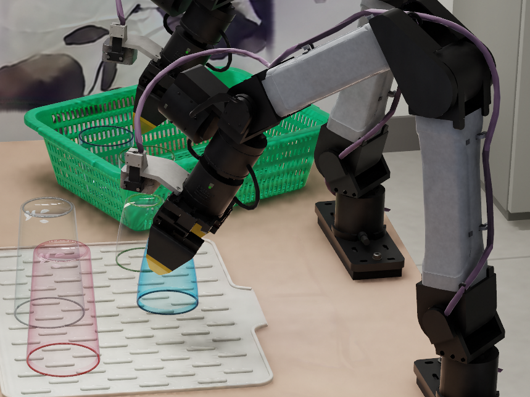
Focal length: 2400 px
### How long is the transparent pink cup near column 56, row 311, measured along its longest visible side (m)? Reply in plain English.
The overall length of the transparent pink cup near column 56, row 311 works out to 0.16 meters.

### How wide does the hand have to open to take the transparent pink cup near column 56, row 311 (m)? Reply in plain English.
The transparent pink cup near column 56, row 311 is approximately 0.07 meters in width.

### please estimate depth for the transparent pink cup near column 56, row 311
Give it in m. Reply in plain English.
The distance from the camera to the transparent pink cup near column 56, row 311 comes out to 2.69 meters.

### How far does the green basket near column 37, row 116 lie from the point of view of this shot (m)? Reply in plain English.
The range from the camera to the green basket near column 37, row 116 is 3.22 meters.

